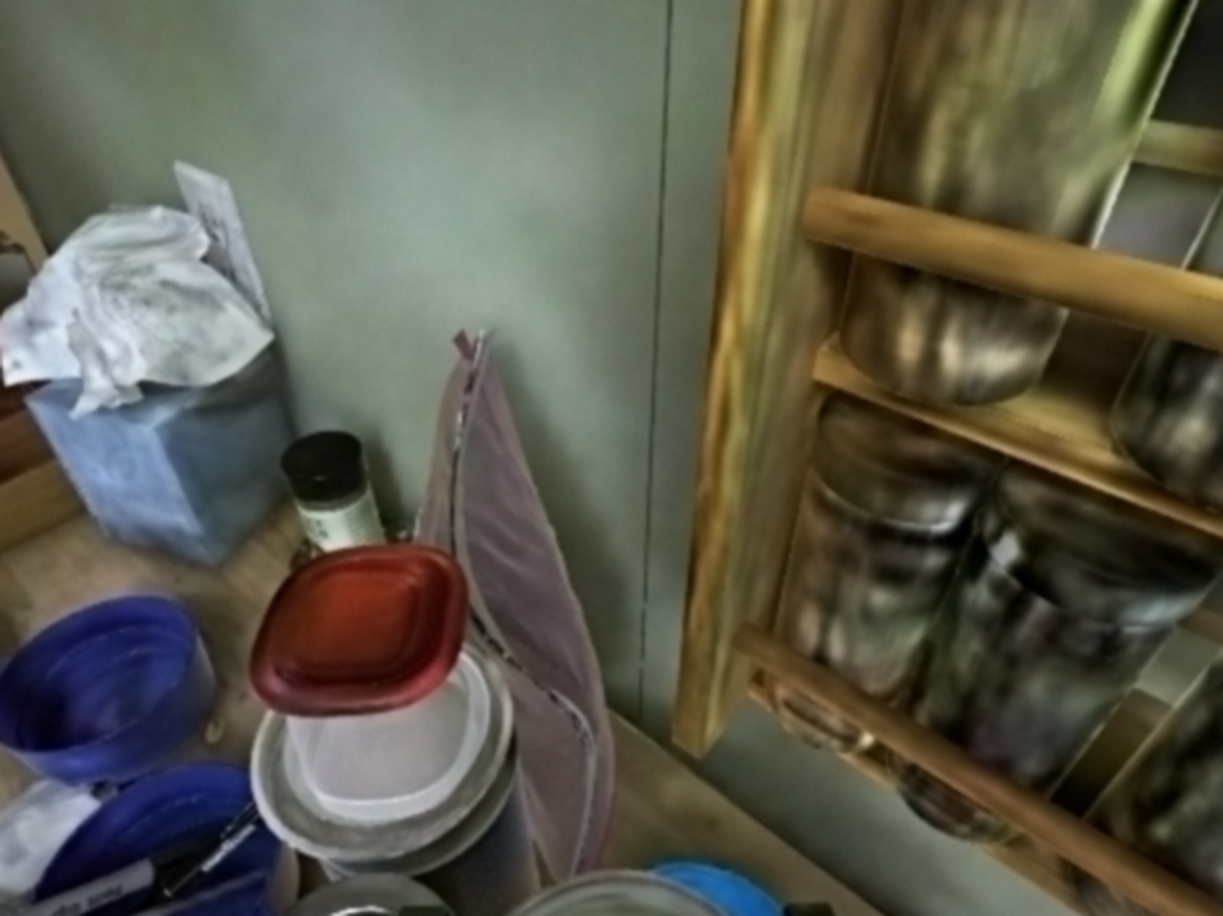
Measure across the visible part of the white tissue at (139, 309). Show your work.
Physical span: about 14.2 cm
Opposite edges: (33, 380), (207, 265)
Apparent span = sqrt((207 - 33)^2 + (380 - 265)^2) = 209 px
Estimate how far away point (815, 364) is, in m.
0.17
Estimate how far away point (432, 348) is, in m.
0.42
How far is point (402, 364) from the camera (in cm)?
45.0
